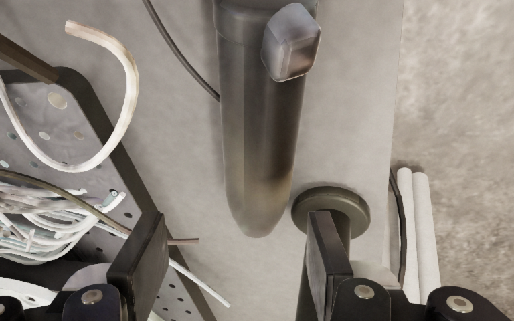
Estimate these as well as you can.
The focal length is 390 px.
Under 100 millimeters from my fingertips to the dark cylinder at x=271, y=63?
yes
Does the ray from the fingers go within 50 millimeters of pixel x=378, y=146?
no
the depth at pixel x=378, y=146?
213 millimeters
What left/right and up/down correction puts pixel x=35, y=244 dead ahead of the jaws?
170 millimeters left, then 96 millimeters down
How much does the wrist need to advance for the fingertips to be even with pixel x=35, y=244?
147 millimeters
How far in the gripper's pointing direction does pixel x=242, y=242 lie beyond the fingertips?
146 millimeters
Report pixel x=242, y=242's offset above or below the gripper's aim line in the tool frame.
94 millimeters down
